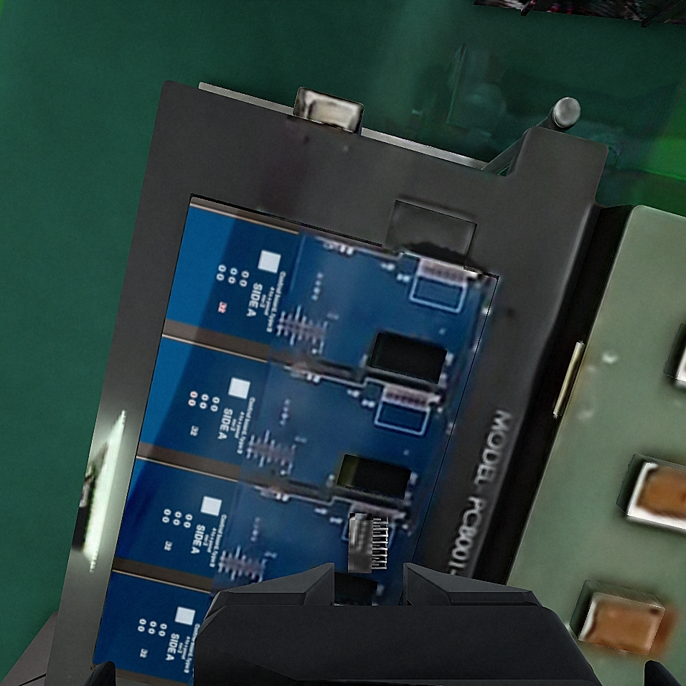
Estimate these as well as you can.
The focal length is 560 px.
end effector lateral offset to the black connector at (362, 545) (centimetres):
left 0.2
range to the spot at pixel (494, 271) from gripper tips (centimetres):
11.3
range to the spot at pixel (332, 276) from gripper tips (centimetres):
10.3
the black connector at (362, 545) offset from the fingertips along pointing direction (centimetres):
1.6
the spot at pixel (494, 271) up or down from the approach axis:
up
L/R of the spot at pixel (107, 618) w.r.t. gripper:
left
